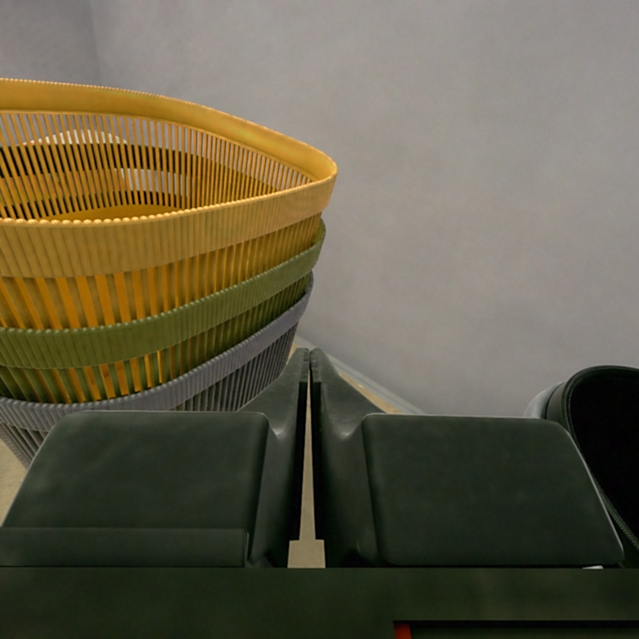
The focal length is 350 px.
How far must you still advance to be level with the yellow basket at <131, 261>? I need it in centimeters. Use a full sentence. Only counting the approach direction, the yellow basket at <131, 261> is forward of the fingertip plane by 1.6 centimetres.
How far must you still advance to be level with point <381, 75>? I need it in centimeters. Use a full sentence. Only counting the approach direction, point <381, 75> is forward of the fingertip plane by 42.1 centimetres.
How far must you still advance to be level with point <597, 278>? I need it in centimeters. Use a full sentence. Only counting the approach direction, point <597, 278> is forward of the fingertip plane by 20.1 centimetres.
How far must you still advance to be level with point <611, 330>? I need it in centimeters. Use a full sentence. Only counting the approach direction, point <611, 330> is forward of the fingertip plane by 16.4 centimetres.
